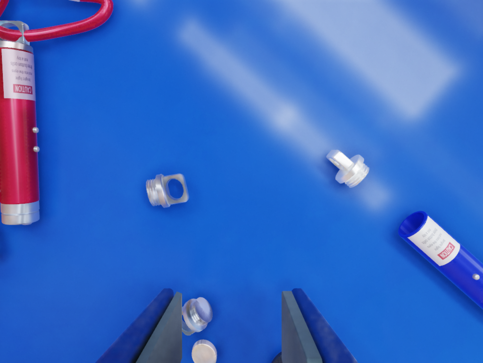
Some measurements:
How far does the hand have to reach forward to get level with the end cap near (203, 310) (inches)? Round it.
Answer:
1
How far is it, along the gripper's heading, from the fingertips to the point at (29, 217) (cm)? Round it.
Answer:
2
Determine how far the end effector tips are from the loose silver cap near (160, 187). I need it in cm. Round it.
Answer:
5
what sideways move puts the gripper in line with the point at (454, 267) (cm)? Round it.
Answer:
8 right
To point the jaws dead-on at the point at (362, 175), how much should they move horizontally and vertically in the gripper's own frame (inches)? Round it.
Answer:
2 right and 2 up
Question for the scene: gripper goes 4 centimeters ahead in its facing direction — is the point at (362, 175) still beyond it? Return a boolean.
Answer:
False
